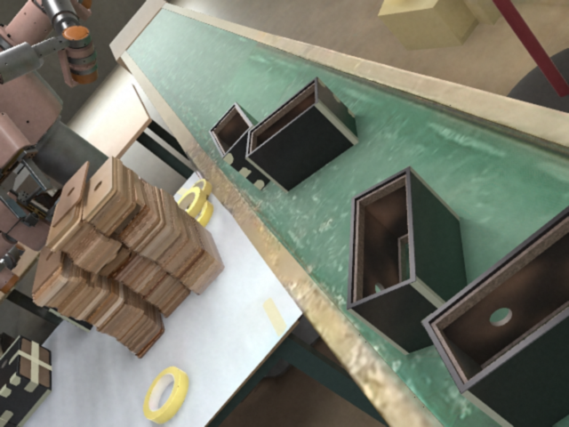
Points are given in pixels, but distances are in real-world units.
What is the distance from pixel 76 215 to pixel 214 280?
1.100 feet

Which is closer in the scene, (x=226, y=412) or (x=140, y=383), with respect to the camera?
(x=226, y=412)

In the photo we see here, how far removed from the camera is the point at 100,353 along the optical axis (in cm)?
156.2

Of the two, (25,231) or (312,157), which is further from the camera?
(25,231)

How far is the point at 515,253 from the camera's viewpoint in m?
0.64

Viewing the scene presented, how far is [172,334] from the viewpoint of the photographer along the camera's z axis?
4.430 feet

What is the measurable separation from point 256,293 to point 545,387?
26.57 inches

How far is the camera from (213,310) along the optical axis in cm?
128.1

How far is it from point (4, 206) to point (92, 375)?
47.8 centimetres

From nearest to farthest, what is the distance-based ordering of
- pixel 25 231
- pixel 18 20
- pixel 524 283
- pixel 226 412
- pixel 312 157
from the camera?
1. pixel 524 283
2. pixel 226 412
3. pixel 312 157
4. pixel 25 231
5. pixel 18 20

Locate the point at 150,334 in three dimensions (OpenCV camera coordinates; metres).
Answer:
(-0.307, 0.277, 1.372)

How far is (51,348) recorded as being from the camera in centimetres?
184.6

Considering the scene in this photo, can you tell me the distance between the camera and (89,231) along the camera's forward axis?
4.045 feet

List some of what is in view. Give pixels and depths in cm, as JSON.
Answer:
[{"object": "brown panel", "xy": [65, 198], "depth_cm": 132.3}]

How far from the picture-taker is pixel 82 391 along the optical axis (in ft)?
4.94

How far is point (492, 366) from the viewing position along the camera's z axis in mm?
584

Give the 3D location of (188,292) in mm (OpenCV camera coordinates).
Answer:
(-223, 184, 1395)

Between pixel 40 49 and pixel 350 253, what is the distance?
34.68 inches
